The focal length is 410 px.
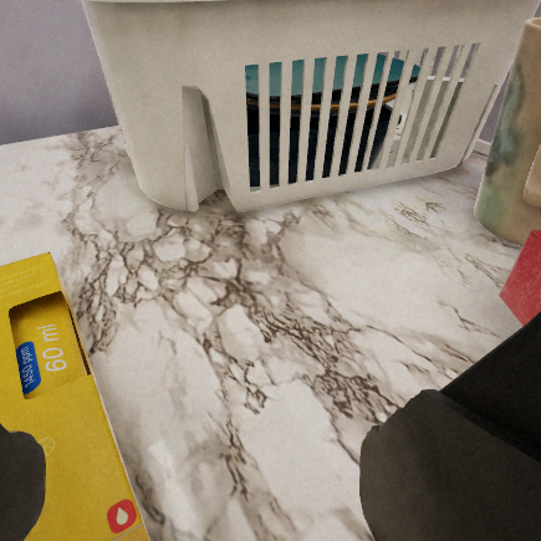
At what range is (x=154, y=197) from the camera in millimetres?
328

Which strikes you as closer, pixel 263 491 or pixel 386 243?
pixel 263 491

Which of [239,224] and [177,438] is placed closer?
[177,438]

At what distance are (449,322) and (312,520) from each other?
0.14m

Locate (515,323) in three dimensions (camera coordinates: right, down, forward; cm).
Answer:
(13.8, 2.8, 24.9)

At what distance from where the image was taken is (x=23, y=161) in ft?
1.30

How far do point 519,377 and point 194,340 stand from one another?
196mm

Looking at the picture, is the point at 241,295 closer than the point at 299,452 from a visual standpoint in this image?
No

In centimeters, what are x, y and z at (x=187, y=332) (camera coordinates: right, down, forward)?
(-4.8, 3.4, 23.1)

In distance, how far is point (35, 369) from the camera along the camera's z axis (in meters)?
0.17

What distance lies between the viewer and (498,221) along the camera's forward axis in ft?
1.01

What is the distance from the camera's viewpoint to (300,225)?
32.0 centimetres

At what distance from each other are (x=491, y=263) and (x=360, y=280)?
0.313ft

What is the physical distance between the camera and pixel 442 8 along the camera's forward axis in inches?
10.81

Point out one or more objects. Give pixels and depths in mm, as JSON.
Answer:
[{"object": "white plastic basket", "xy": [226, 25], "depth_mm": 226}]

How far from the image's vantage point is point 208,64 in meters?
0.24

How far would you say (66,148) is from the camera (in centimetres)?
42.5

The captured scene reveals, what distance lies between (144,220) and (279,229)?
0.11 meters
